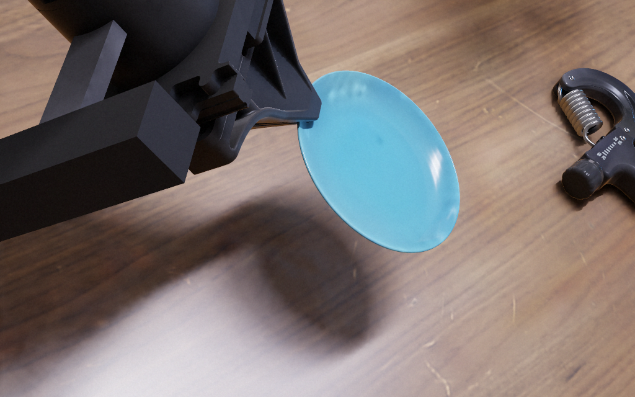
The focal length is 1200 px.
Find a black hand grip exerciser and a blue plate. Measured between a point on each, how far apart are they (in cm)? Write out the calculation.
Black hand grip exerciser: at (578, 185), depth: about 71.9 cm
Blue plate: at (374, 129), depth: about 59.7 cm
Gap in the image plane: about 13.1 cm
Depth gap = 71.9 - 59.7 = 12.2 cm
Total distance = sqrt(gap in the image plane^2 + depth gap^2) = sqrt(13.1^2 + 12.2^2) = 17.9 cm
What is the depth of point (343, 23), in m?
0.732
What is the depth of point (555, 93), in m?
0.773
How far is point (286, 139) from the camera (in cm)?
66.3
